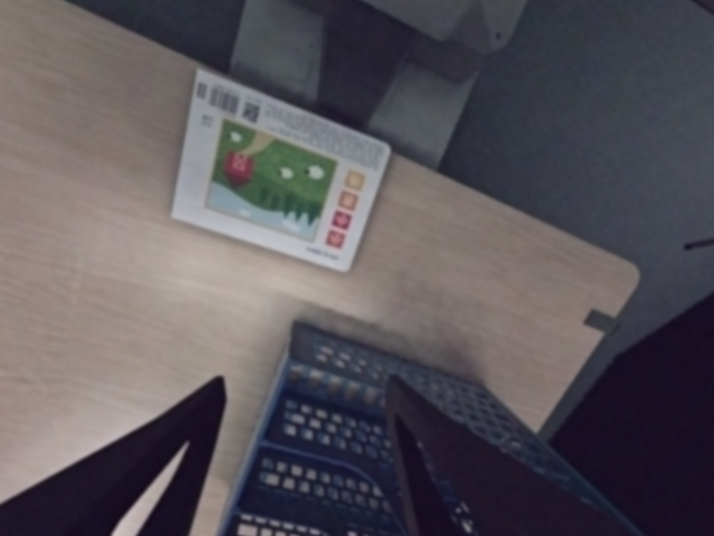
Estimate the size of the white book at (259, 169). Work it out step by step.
Physical size ≈ 17.9 cm
Endpoints: (183, 142), (371, 208)
Size in pixels = √((371 − 183)² + (208 − 142)²) = 199 px
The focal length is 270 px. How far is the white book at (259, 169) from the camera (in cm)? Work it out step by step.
Depth = focal length × physical size / size in pixels = 270 × 17.9 / 199 = 24.3 cm
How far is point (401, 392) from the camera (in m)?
0.09
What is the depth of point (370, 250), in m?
0.29
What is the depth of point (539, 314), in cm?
32.0
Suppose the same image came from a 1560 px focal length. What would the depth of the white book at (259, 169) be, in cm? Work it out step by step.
Depth = focal length × physical size / size in pixels = 1560 × 17.9 / 199 = 140.3 cm
